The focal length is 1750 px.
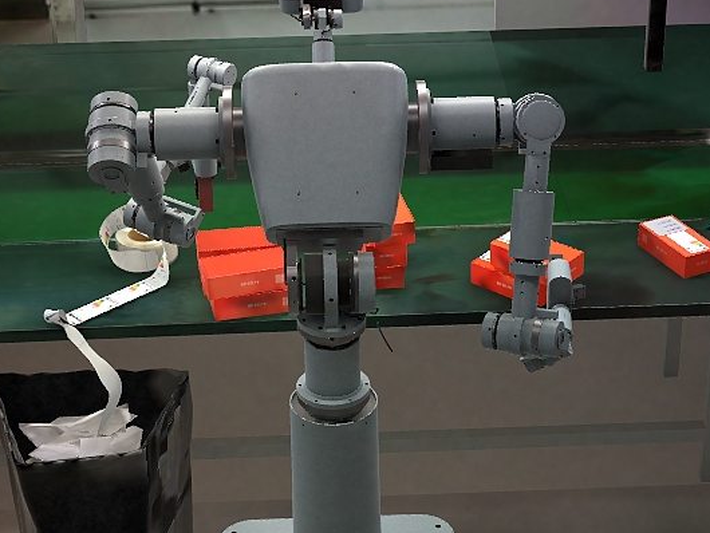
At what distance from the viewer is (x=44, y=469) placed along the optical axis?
3547 millimetres

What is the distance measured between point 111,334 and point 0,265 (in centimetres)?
40.0

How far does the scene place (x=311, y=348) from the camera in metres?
3.112

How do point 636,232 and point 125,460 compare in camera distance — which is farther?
point 636,232

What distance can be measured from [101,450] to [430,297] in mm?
782

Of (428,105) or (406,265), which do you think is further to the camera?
(406,265)

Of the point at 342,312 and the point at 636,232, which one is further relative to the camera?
the point at 636,232

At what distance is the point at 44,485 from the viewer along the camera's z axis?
11.705 feet

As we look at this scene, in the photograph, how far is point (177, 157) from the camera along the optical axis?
3116mm

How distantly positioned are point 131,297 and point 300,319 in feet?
2.703

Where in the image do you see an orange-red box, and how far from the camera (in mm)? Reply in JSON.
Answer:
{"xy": [659, 237], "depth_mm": 3925}

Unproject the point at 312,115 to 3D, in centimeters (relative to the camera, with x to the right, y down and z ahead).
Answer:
(-7.4, -26.3, 305.0)

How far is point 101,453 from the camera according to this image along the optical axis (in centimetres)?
365.5

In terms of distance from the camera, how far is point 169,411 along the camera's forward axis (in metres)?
3.716

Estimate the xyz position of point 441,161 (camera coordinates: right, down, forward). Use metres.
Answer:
(0.155, -0.189, 3.136)

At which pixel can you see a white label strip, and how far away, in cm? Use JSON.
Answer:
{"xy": [103, 366], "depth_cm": 373.8}

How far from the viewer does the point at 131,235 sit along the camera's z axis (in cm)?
399.8

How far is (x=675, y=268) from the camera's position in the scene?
12.760 feet

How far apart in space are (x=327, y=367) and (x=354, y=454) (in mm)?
181
